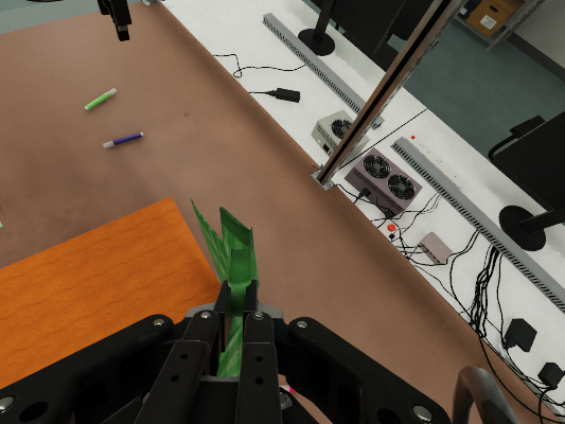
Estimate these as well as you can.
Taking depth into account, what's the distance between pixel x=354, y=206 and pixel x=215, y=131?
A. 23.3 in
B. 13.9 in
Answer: A.
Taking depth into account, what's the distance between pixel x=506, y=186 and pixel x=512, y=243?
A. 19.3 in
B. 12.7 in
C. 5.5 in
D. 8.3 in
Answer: B.
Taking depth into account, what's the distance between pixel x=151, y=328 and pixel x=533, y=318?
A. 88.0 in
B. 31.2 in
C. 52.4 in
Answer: C.
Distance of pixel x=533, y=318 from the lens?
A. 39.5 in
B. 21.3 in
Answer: A.
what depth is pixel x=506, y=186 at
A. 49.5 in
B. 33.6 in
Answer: A.
